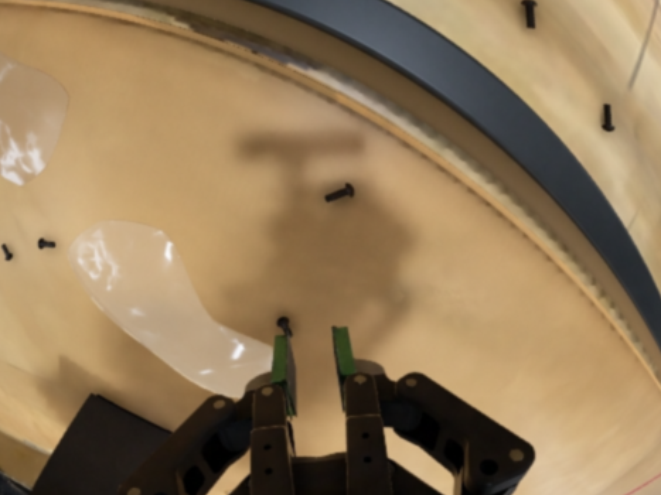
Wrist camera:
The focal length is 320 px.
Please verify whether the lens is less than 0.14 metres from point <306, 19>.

Yes.

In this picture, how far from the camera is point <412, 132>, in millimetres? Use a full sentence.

From the viewpoint of this photo, point <412, 132> is 163 millimetres away.

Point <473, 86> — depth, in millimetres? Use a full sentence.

The camera is separated from point <473, 86> by 101 millimetres.

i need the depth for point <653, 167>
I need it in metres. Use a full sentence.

Point <653, 167> sits 0.163 metres from the camera.

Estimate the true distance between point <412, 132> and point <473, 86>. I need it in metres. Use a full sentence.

Point <412, 132> and point <473, 86> sit about 0.063 metres from each other.

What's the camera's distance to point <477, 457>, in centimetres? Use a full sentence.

Point <477, 457> is at a depth of 7.1 centimetres.

